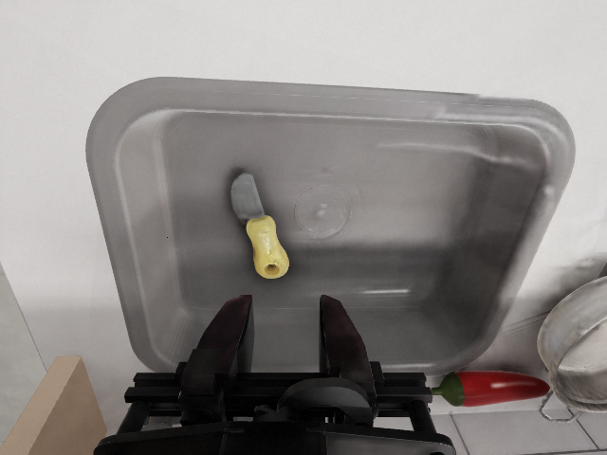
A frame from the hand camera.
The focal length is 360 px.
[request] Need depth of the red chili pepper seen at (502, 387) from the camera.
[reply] 240 mm
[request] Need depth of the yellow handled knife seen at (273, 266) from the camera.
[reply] 238 mm
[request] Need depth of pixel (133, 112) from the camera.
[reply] 147 mm
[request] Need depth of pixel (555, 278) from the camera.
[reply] 218 mm
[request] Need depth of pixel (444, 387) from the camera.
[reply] 242 mm
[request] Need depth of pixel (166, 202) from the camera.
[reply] 212 mm
